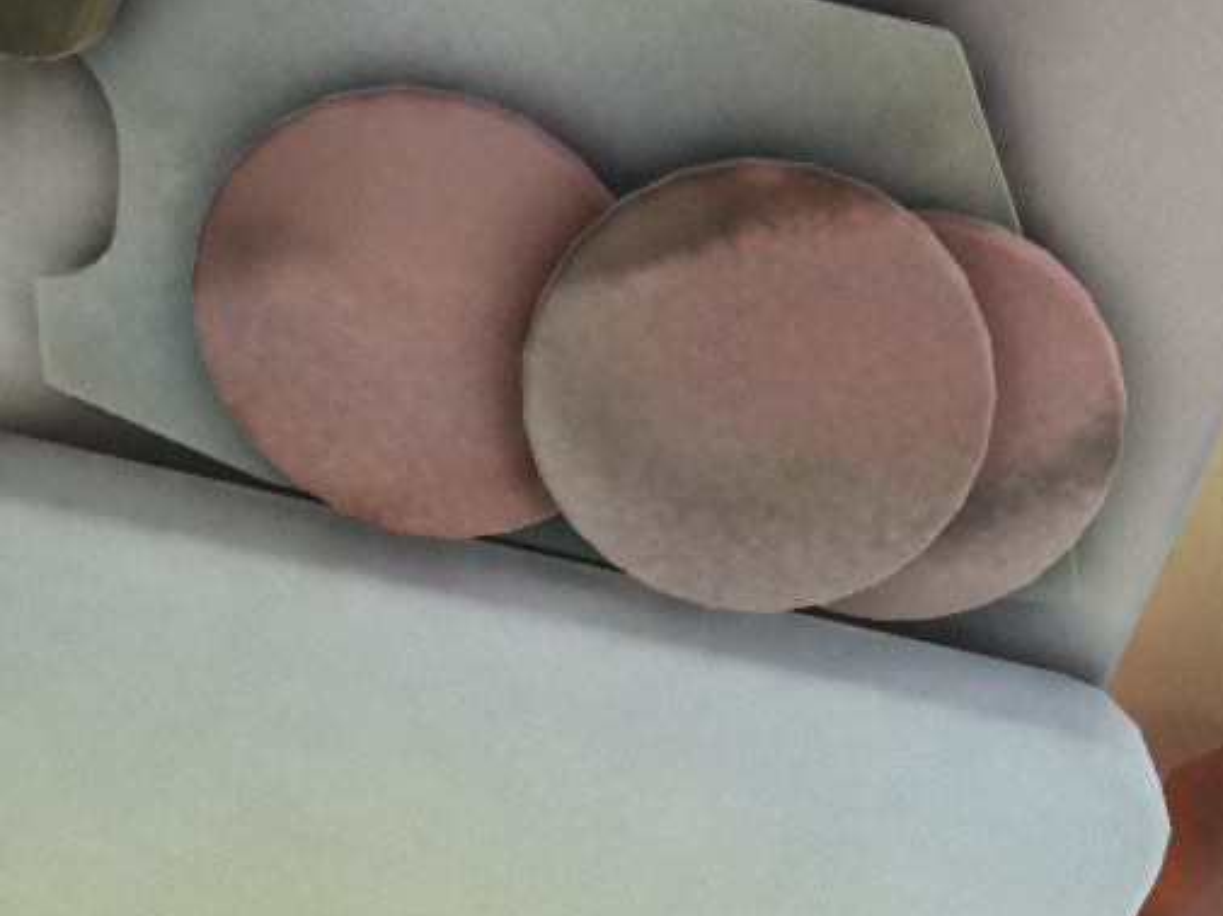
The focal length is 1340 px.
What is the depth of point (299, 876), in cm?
21.9
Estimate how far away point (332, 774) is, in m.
0.208
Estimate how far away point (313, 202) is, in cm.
17.1
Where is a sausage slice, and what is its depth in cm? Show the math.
Location: (674, 357)
Edges: (523, 385), (995, 385)
Size in pixels = 995 - 523 = 472 px
Real size ~ 6.2 cm
Depth = focal length * real size / size in pixels = 1340 * 6.2 / 472 = 17.6 cm
